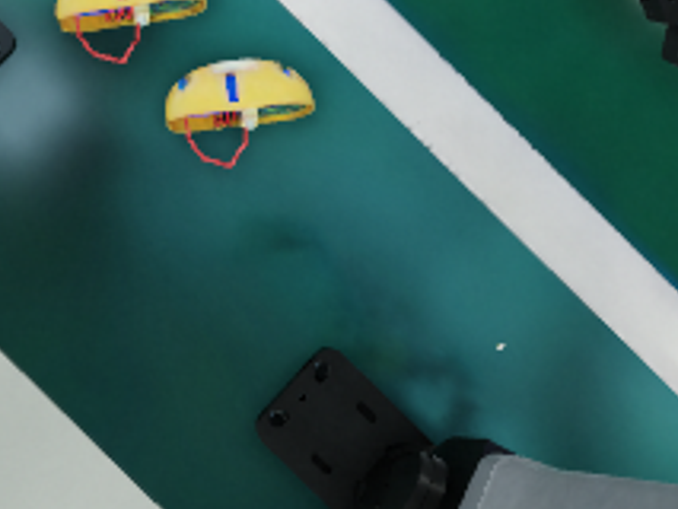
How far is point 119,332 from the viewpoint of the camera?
528mm

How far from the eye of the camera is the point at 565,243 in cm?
58.0

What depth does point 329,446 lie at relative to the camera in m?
0.55

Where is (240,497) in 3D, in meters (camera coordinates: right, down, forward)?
(-0.061, 0.142, 0.546)

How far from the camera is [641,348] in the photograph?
0.59 metres

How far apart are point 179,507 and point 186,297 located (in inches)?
4.80

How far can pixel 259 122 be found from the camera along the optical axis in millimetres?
536

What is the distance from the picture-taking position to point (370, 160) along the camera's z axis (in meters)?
0.56

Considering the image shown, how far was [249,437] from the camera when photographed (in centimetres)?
54.6

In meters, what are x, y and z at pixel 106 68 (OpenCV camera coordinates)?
(-0.144, -0.115, 0.521)

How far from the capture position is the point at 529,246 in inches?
22.70

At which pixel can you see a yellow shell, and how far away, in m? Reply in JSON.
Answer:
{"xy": [195, 93], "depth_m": 0.506}
